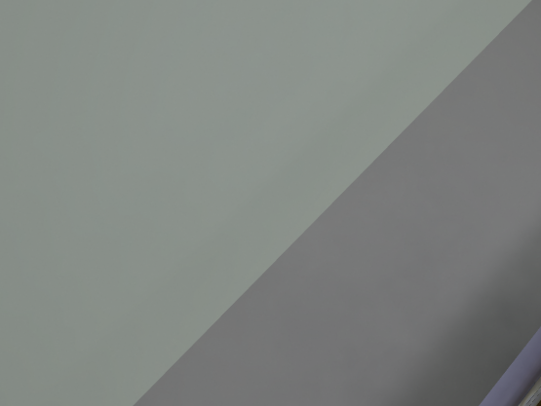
point (491, 239) z-depth (centimeters) = 363
point (435, 167) to point (506, 196) straight line (centimeters) = 33
point (483, 347) camera depth (centimeters) = 338
distance from camera to point (435, 167) (centimeters) = 384
point (362, 323) depth from viewpoint (centimeters) = 346
